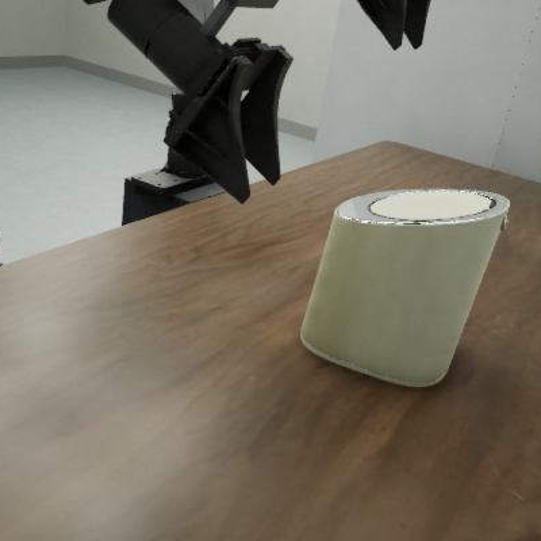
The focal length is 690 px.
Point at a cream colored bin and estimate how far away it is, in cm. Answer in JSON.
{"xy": [365, 295], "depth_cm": 56.4}
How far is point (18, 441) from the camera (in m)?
0.443
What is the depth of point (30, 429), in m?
0.455
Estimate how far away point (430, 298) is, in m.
0.549
